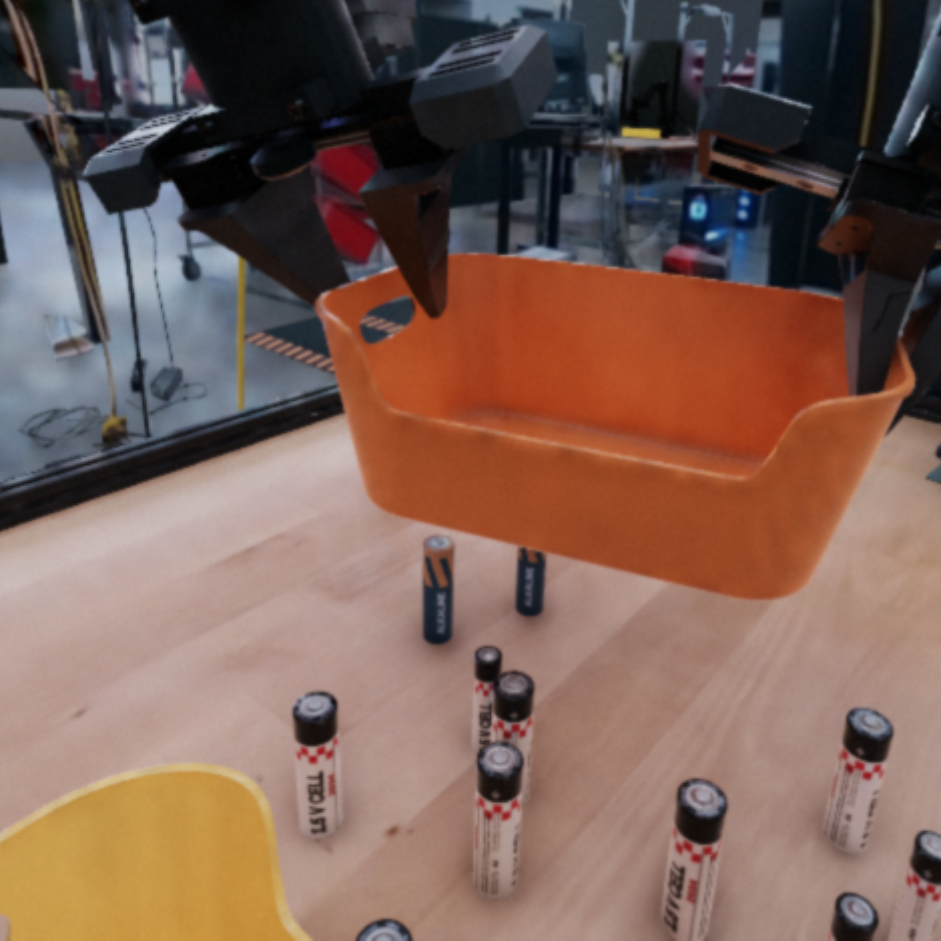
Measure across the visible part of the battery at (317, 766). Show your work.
Physical size: about 5.1 cm
Opposite edges: (314, 692), (320, 840)
Apparent size = sqrt((320 - 314)^2 + (840 - 692)^2) = 148 px
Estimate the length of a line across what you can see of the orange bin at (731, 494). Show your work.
Physical size: about 17.4 cm
Opposite edges: (339, 387), (872, 458)
Apparent size = sqrt((872 - 339)^2 + (458 - 387)^2) = 538 px
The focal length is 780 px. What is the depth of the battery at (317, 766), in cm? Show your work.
Distance from the camera = focal length * physical size / apparent size = 780 * 5.1 / 148 = 26.9 cm
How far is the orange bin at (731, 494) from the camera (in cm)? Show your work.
Distance from the camera = focal length * physical size / apparent size = 780 * 17.4 / 538 = 25.2 cm
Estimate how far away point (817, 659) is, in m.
0.356
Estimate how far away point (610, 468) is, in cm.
24.9
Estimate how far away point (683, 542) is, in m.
0.253
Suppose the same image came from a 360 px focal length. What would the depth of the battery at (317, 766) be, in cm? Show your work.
Distance from the camera = focal length * physical size / apparent size = 360 * 5.1 / 148 = 12.4 cm
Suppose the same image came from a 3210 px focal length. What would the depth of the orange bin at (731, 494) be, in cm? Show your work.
Distance from the camera = focal length * physical size / apparent size = 3210 * 17.4 / 538 = 103.8 cm
